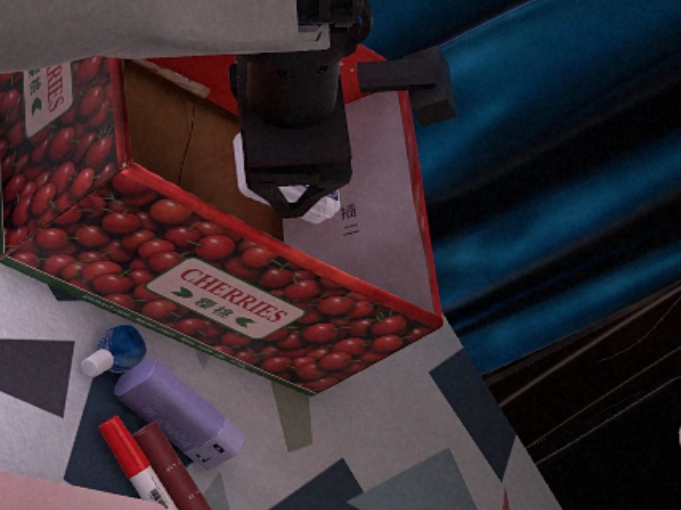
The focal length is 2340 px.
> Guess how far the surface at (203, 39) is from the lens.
1.26 meters
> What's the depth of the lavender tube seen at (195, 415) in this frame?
1.47 meters
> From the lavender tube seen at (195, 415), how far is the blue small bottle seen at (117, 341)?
0.07 meters
